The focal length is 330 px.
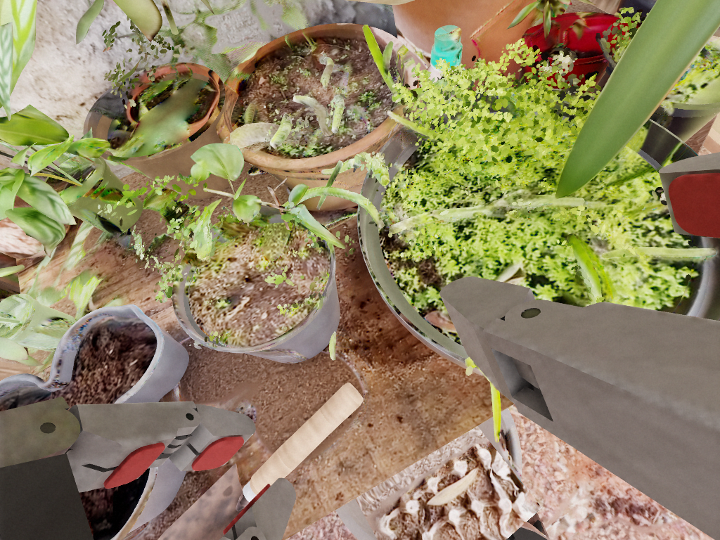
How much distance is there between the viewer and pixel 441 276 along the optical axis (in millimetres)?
262

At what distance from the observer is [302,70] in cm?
46.4

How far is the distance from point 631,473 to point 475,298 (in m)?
0.069

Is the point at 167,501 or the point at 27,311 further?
the point at 27,311

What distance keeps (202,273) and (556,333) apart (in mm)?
271

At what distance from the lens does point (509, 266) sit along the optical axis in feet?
0.834

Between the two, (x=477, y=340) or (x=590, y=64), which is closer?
(x=477, y=340)

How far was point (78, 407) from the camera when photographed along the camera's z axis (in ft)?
0.556

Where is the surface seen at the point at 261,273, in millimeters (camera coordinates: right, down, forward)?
(-87, 3, 288)

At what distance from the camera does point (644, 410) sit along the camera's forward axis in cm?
6.6

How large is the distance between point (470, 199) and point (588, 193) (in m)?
0.095

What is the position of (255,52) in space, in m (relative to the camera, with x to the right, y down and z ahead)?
(-0.148, -0.309, 0.465)

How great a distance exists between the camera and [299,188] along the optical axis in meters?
0.228

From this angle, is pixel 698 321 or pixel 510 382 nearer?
pixel 698 321

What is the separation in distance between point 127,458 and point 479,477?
50.3 centimetres

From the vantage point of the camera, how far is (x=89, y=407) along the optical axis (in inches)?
6.84

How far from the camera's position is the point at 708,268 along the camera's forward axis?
0.233 meters

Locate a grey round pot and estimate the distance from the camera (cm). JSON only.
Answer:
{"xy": [226, 273], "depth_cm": 28.5}
